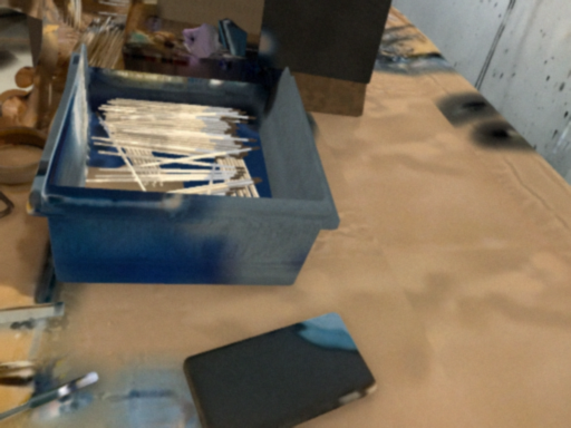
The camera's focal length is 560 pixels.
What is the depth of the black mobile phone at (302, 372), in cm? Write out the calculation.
Real size ≈ 18.4 cm
Opposite edges: (195, 405), (361, 354)
Size in pixels = √((361 - 195)² + (405 - 354)²) = 174 px
Distance from the camera = focal length × real size / size in pixels = 560 × 18.4 / 174 = 59.2 cm
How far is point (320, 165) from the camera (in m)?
0.69
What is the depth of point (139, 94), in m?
0.88
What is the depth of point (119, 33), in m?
1.11
